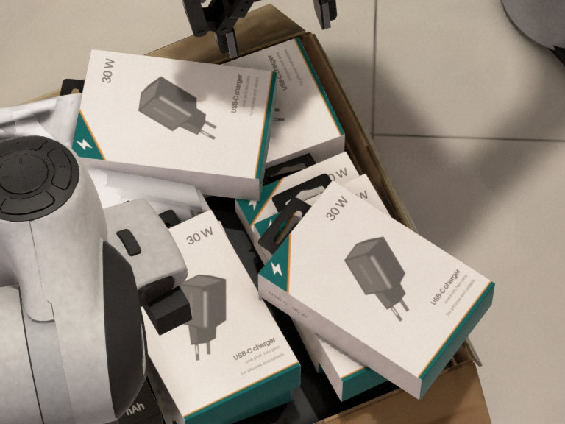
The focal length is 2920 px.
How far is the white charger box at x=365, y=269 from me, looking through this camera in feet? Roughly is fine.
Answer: 7
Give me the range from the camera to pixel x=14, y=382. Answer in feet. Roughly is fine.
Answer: 6
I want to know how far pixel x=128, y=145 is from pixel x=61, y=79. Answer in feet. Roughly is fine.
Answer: 1
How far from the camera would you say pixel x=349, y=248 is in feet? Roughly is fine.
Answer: 7
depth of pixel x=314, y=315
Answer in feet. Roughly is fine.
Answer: 7
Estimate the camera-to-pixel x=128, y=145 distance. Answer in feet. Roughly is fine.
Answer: 7
